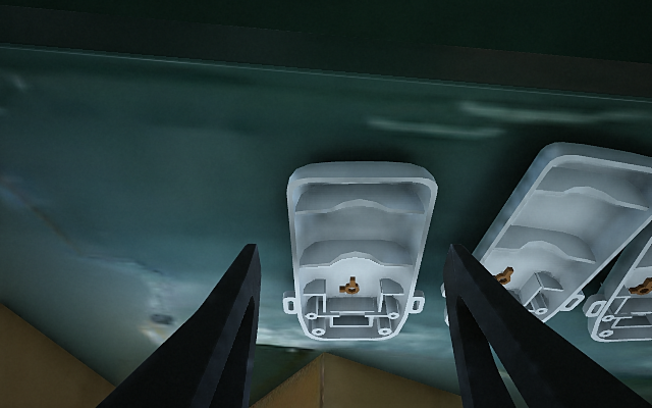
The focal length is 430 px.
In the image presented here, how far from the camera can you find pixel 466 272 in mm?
113

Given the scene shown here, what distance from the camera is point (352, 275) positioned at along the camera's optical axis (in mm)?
167

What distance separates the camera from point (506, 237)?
14.5cm

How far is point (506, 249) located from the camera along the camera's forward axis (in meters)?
0.144

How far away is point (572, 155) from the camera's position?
114 mm

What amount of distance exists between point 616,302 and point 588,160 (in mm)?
88

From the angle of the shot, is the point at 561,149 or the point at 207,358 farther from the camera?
the point at 561,149

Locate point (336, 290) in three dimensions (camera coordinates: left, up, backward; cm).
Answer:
(-0.4, -3.5, -17.3)

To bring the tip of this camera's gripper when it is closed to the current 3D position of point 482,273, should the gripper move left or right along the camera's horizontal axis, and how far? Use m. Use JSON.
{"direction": "right", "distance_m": 0.032}

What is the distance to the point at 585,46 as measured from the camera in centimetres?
86.4

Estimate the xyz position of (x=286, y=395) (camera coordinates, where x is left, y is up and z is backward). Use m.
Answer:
(0.020, -0.099, -0.223)

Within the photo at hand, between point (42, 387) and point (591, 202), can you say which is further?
point (42, 387)

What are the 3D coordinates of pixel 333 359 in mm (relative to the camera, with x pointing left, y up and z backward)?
(-4, -76, -210)

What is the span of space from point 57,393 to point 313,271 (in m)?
0.140

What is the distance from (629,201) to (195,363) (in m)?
0.130

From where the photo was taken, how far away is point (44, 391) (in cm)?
19.3

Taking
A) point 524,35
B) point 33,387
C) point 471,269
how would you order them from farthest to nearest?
point 524,35, point 33,387, point 471,269

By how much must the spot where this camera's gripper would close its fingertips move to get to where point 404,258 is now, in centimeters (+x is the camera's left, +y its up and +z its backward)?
(-1.9, -0.3, -1.8)

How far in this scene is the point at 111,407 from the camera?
0.232 feet

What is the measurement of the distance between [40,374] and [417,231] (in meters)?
0.179

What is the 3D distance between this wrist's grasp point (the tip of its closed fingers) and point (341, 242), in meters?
0.021

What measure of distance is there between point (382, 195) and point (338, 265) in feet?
0.136

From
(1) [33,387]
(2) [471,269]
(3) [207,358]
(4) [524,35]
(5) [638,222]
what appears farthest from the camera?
(4) [524,35]

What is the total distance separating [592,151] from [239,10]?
2.673 ft

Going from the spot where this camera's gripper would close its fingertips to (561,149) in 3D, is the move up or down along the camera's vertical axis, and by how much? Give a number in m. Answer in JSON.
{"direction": "up", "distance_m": 0.031}

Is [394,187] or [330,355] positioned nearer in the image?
[394,187]

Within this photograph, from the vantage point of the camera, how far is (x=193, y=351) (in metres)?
0.083
